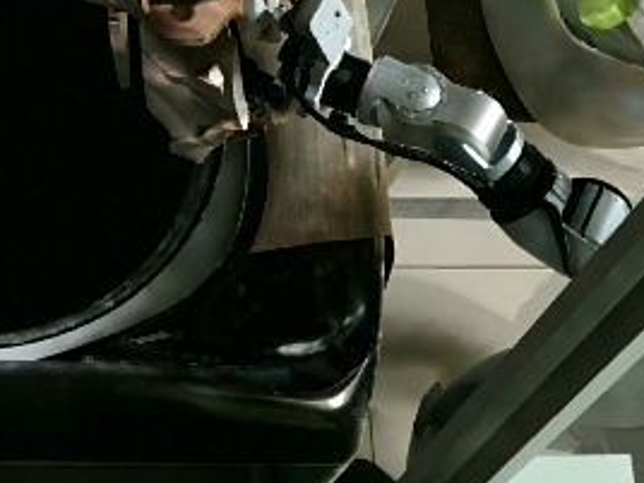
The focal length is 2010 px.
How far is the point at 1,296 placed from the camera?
7.010 feet

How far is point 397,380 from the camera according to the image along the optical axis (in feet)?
8.586

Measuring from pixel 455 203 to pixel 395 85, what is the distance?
1.153 metres

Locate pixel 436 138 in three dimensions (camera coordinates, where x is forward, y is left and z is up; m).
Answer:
(1.590, -0.090, 0.082)

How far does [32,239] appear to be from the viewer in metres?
2.182

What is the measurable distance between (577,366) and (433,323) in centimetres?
135.8

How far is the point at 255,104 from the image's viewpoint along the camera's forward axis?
1.638 m

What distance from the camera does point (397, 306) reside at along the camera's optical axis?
2.656m

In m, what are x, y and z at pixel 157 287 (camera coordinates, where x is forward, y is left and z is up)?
(1.738, 0.142, -0.039)

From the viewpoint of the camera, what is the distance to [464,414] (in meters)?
1.475

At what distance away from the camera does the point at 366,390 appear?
1662 mm

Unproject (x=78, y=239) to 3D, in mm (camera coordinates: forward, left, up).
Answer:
(2200, 267, 3)

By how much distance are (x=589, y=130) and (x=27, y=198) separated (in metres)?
0.623

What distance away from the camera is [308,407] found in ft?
5.327

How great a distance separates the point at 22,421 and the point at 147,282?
0.757 ft

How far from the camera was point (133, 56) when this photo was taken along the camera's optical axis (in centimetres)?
209.7

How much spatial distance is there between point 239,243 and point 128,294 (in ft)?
0.353
